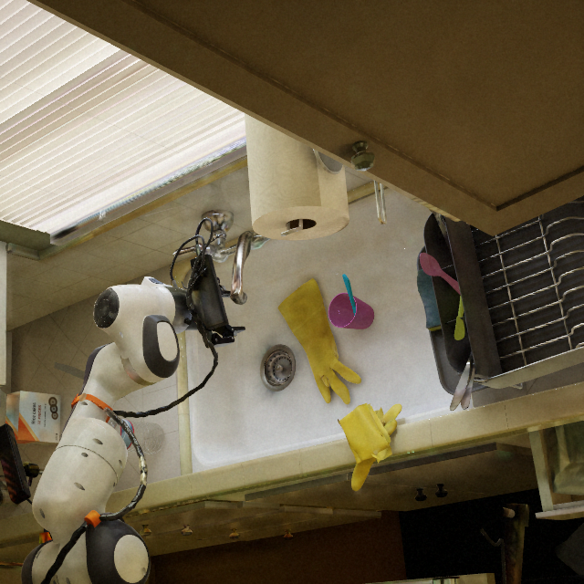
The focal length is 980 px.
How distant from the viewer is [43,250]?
7.399 feet

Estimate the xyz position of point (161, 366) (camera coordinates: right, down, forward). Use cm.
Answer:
(-22.2, 12.7, 168.0)

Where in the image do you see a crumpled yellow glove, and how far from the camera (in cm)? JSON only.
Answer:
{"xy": [369, 429], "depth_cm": 185.1}

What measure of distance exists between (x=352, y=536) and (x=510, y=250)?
1.499m

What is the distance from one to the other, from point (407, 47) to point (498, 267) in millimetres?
834

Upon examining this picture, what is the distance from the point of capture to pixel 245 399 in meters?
2.368

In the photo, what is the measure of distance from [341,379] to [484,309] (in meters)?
0.560

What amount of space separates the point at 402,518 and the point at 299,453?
990 mm

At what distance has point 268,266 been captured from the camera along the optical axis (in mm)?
2299

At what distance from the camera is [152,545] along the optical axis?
299.9 centimetres

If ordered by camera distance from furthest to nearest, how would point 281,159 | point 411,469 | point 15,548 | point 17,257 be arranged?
point 15,548 → point 17,257 → point 411,469 → point 281,159

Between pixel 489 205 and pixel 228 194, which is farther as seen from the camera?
pixel 228 194

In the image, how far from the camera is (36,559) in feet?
4.867

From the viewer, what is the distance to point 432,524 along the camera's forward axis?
2.806 meters

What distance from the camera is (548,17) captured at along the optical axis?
0.974 meters

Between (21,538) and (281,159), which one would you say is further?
(21,538)

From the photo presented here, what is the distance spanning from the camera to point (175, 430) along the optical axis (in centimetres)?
224.4

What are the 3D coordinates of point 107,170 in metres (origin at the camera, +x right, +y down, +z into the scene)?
(-0.356, -0.235, 1.899)

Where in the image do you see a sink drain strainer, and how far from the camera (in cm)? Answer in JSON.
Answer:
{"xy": [278, 363], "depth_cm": 235.3}
